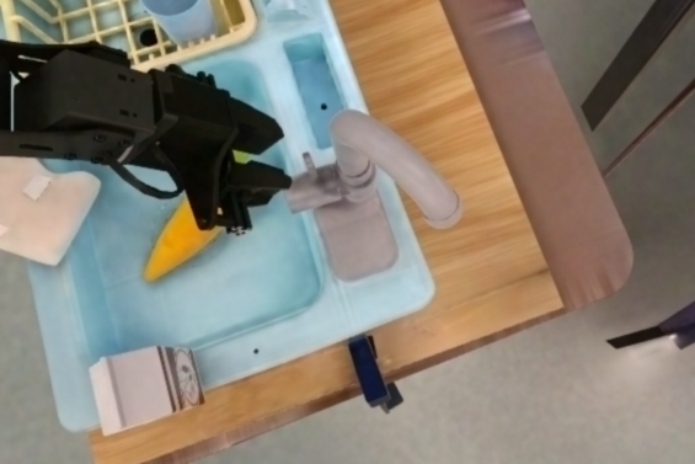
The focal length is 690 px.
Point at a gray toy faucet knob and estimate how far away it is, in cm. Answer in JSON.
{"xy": [308, 190], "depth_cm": 45.0}
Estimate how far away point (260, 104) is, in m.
0.575
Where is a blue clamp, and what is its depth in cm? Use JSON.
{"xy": [368, 355], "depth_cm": 51.7}
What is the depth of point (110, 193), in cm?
56.2
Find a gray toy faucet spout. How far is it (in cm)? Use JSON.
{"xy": [354, 134], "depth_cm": 35.1}
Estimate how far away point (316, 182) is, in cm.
45.1
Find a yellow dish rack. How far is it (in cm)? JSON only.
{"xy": [233, 15], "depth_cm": 58.4}
